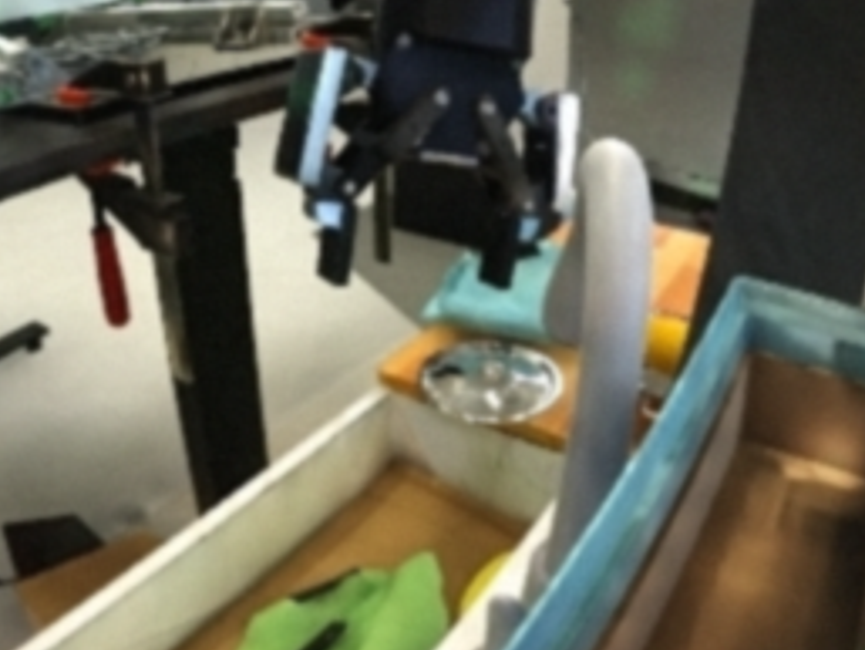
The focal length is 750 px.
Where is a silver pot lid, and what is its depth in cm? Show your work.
Position in the image: (486, 395)
Endpoints: (417, 382), (562, 382)
Span in the image = 562 − 417 = 145 px
Real span ≈ 9.8 cm
Depth = focal length × real span ÷ span in the image = 750 × 9.8 ÷ 145 = 50.7 cm
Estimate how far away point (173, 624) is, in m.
0.386
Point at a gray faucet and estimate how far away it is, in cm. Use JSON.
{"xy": [610, 240], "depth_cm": 20.5}
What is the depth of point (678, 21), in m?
1.042
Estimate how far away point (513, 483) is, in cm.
48.1
